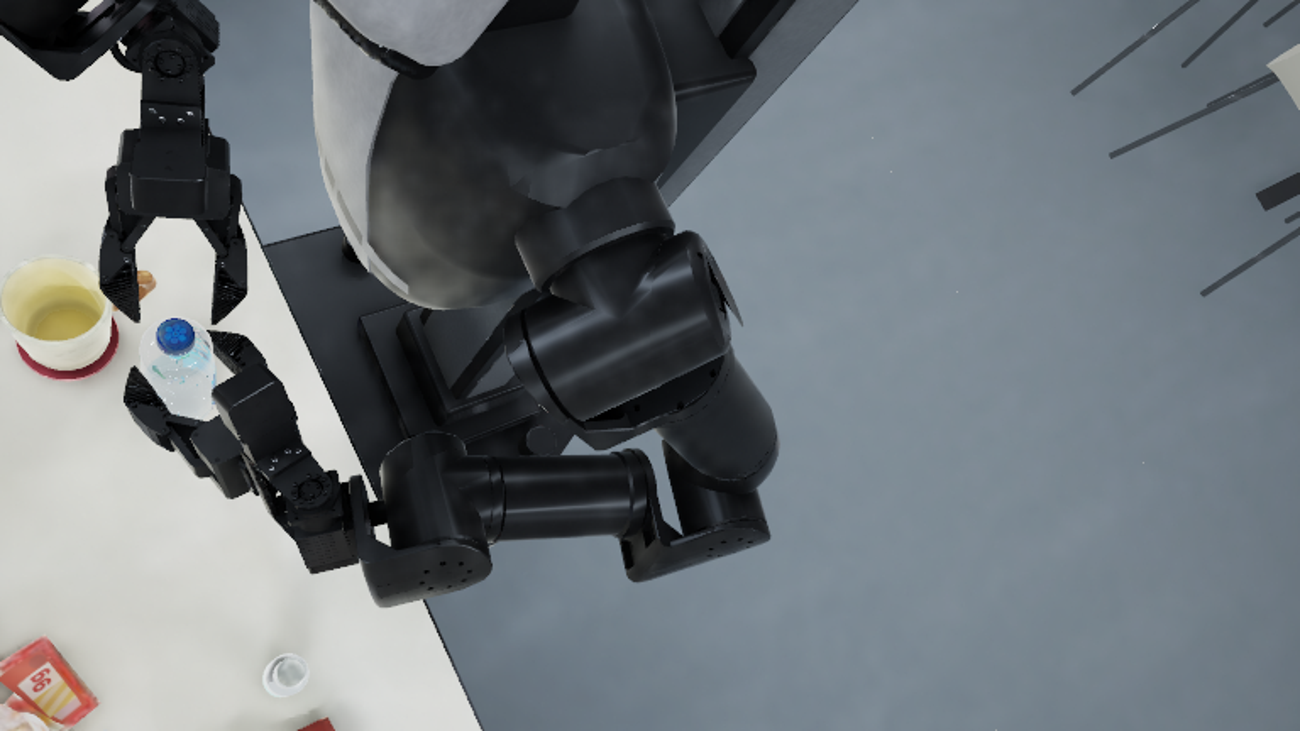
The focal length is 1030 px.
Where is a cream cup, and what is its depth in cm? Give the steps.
Position in the image: (48, 308)
Opposite edges: (29, 258), (87, 365)
Apparent size = √((87 − 29)² + (365 − 258)²) = 122 px
True size ≈ 12.4 cm
Depth = focal length × true size / apparent size = 1030 × 12.4 / 122 = 104.7 cm
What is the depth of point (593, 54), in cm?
65.8
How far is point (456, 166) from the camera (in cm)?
64.6
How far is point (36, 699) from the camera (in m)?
0.950
